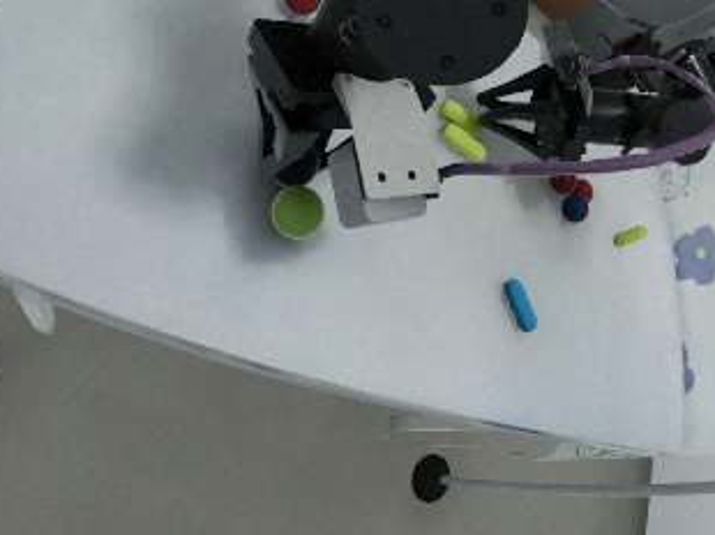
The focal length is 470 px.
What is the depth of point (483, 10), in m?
0.129
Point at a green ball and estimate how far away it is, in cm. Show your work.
Pixel: (291, 204)
Endpoints: (298, 184), (298, 239)
Size in the image = 239 − 184 = 55 px
True size ≈ 3.5 cm
Distance = focal length × true size ÷ size in the image = 470 × 3.5 ÷ 55 = 29.9 cm
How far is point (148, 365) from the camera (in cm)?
94.0
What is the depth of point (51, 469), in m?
0.777
